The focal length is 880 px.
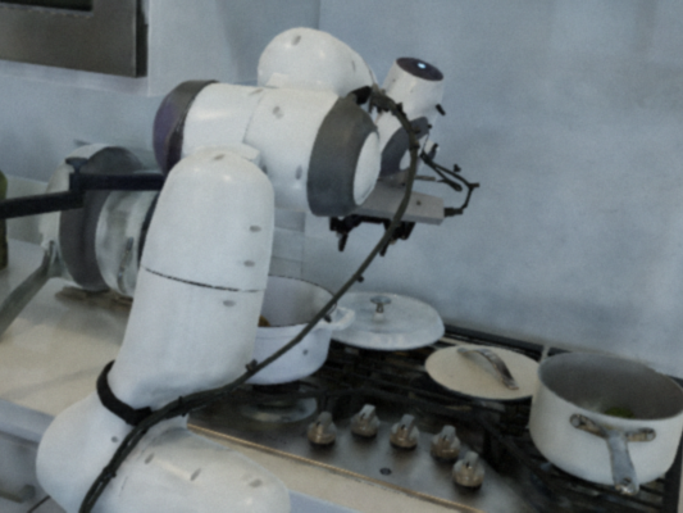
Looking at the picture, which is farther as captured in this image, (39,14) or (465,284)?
(465,284)

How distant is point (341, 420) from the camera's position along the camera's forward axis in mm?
1344

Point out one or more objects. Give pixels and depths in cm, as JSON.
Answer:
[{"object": "cream pot lid", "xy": [504, 382], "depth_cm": 139.9}, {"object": "white pot", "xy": [569, 421], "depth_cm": 114.3}, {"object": "hob grate", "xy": [504, 445], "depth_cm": 124.7}]

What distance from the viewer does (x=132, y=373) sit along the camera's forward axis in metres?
0.73

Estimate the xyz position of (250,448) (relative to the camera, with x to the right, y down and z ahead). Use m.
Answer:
(-0.132, 0.278, 1.272)

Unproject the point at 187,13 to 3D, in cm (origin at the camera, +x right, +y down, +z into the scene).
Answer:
(-21.7, -34.3, 123.7)

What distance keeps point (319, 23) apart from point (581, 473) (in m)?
0.95

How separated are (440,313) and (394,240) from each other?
13.65 inches

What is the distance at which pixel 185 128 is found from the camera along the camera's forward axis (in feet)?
2.59

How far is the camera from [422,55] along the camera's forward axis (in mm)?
1603

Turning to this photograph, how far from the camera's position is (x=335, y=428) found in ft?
4.19

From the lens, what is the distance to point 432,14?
157.7 centimetres

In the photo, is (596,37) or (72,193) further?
(596,37)

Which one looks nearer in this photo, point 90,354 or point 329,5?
point 90,354

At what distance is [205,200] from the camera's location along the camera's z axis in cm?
70.7

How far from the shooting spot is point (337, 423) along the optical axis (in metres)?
1.33

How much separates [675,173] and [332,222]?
1.948ft

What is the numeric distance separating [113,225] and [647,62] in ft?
3.21
